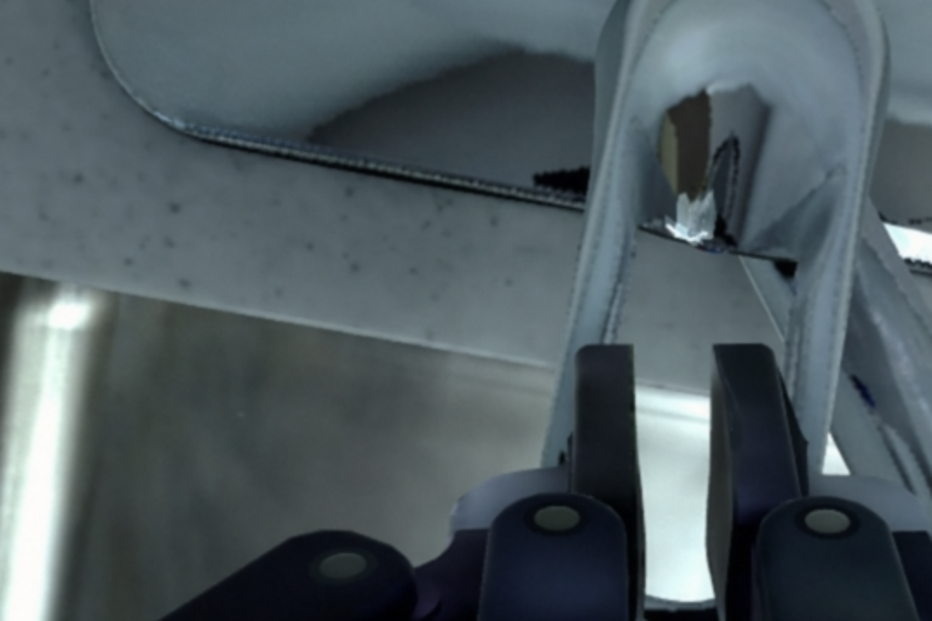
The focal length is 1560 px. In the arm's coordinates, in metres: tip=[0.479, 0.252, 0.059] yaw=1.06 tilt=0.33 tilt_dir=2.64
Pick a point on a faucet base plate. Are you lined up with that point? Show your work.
Faucet base plate: at (273, 26)
Where the gripper would land: (647, 313)
Offset right in the picture ≈ -0.074 m
Offset up in the picture ≈ 0.059 m
Picture right, in the arm's axes = (cos(yaw), sin(yaw)) = (cos(1.06), sin(1.06)) = (0.489, 0.872)
Picture up, in the arm's axes = (-sin(yaw), cos(yaw)) = (-0.872, 0.489)
Move = offset right × picture right + offset up × picture up = -0.074 × (0.489, 0.872) + 0.059 × (-0.872, 0.489) = (-0.088, -0.036) m
Goal = tip + move = (0.479, 0.252) + (-0.088, -0.036) = (0.391, 0.216) m
Distance to move = √((-0.088)² + (-0.036)²) = 0.095 m
Lined up (within 0.02 m)? 0.095 ≥ 0.02, so no
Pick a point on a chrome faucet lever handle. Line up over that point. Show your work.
Chrome faucet lever handle: at (776, 51)
Where the gripper would land: (647, 313)
Offset right in the picture ≈ 0.017 m
Offset up in the picture ≈ 0.046 m
Picture right, in the arm's axes = (cos(yaw), sin(yaw)) = (cos(1.06), sin(1.06)) = (0.489, 0.872)
Picture up, in the arm's axes = (-sin(yaw), cos(yaw)) = (-0.872, 0.489)
Move = offset right × picture right + offset up × picture up = 0.017 × (0.489, 0.872) + 0.046 × (-0.872, 0.489) = (-0.032, 0.037) m
Goal = tip + move = (0.479, 0.252) + (-0.032, 0.037) = (0.447, 0.289) m
Distance to move = √((-0.032)² + 0.037²) = 0.049 m
Lined up before the move (within 0.02 m)? 0.049 ≥ 0.02, so no
